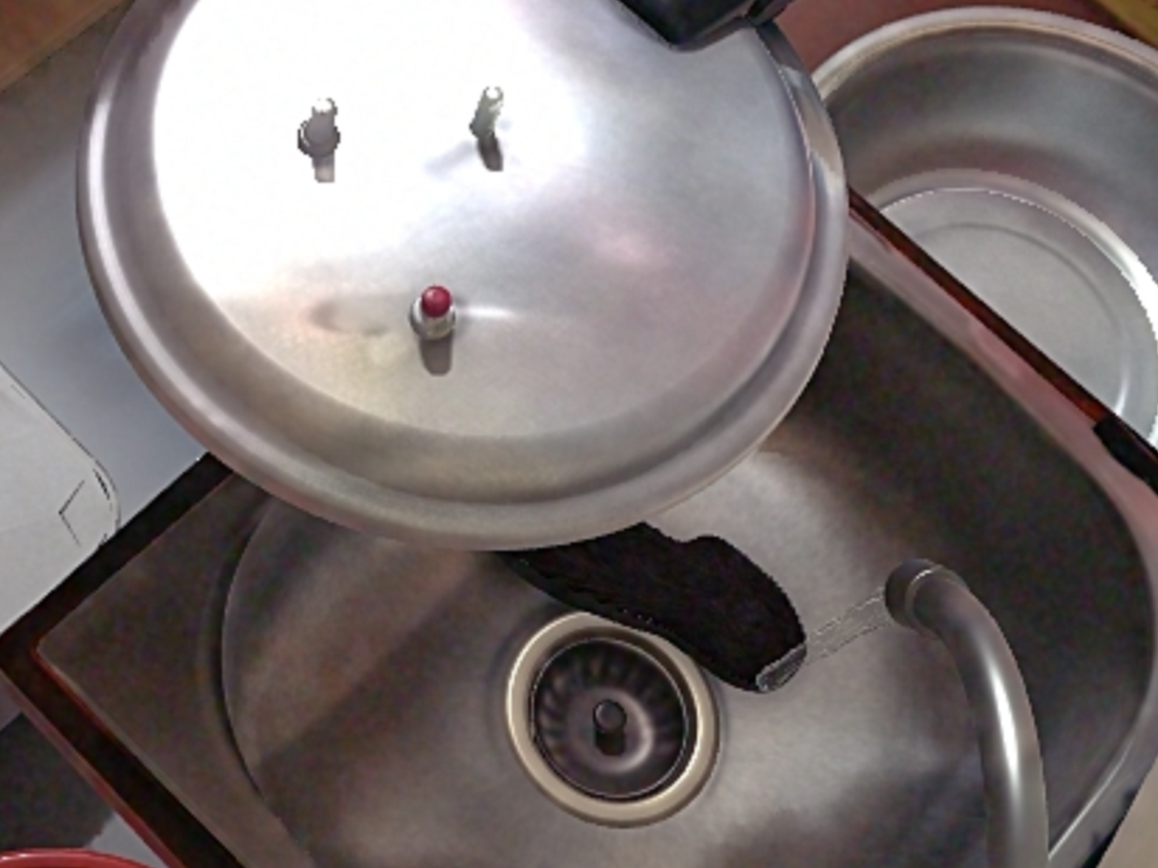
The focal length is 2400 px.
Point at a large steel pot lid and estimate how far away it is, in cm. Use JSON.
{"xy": [600, 251], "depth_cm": 73.9}
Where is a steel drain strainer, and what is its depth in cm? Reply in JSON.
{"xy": [619, 734], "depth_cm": 113.0}
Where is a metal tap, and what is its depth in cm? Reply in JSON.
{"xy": [909, 594], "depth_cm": 75.3}
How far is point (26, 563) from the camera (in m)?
1.485
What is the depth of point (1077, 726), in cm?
105.9
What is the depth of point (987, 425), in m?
1.101
